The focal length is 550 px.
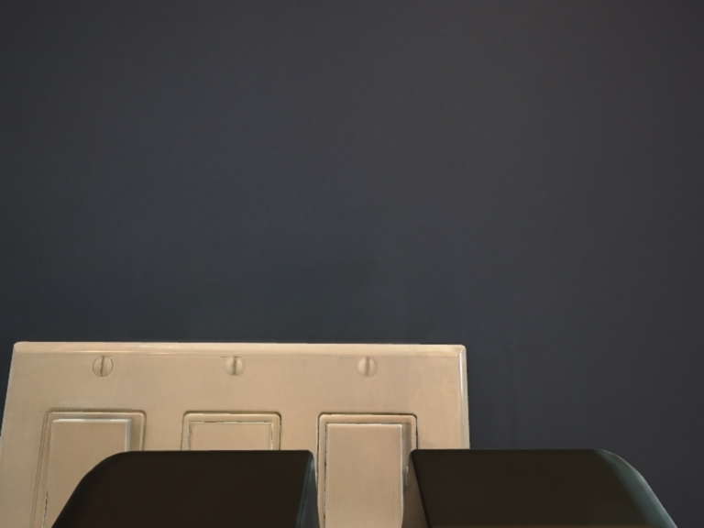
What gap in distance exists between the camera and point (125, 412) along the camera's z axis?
0.19 meters

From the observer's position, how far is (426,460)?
0.155ft

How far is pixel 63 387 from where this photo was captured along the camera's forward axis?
188 mm

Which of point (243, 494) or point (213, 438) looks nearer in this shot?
point (243, 494)

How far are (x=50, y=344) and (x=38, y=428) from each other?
1.14 inches

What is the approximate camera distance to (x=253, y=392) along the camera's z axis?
18.7cm

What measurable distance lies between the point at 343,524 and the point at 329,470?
0.056 feet

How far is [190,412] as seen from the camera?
0.610 feet

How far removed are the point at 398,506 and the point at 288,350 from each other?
6.3 cm

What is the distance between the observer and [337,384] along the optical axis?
0.614 feet

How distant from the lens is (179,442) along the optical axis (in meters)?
0.18

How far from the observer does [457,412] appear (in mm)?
184

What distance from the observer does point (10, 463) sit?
0.600ft

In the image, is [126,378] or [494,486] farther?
[126,378]

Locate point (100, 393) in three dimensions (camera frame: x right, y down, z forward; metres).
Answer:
(-0.087, 0.045, 0.188)

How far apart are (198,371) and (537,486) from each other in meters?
0.16

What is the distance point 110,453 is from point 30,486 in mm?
30

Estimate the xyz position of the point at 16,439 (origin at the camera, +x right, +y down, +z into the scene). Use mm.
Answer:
(-114, 59, 185)

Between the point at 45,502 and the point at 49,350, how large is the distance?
1.97 inches

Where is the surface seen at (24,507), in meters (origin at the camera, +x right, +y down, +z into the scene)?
(-0.108, 0.080, 0.180)

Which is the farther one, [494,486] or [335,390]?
[335,390]
